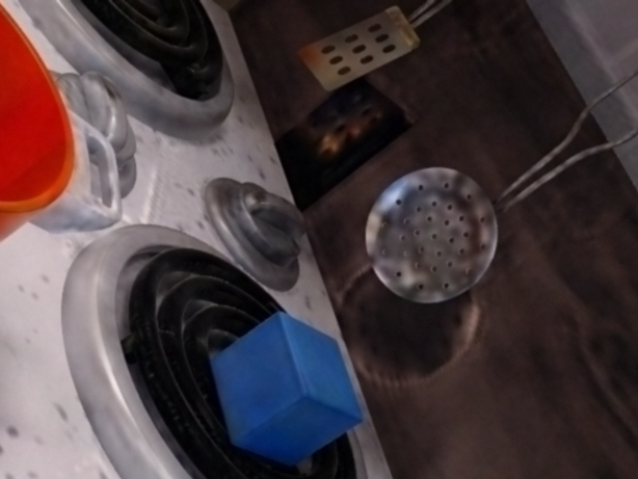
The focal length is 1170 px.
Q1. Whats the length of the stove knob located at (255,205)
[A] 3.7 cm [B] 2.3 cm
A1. [A]

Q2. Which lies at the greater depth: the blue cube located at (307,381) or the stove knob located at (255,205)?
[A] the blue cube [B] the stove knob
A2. [B]

